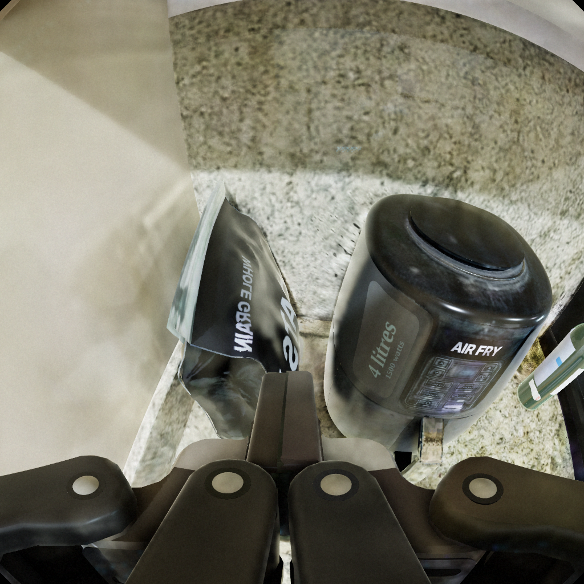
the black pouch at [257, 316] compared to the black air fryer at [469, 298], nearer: the black air fryer
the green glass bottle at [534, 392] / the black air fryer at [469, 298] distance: 418 mm
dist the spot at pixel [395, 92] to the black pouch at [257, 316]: 331 mm
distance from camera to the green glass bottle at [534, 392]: 370 mm
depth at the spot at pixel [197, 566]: 16 mm
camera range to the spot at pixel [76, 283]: 218 mm
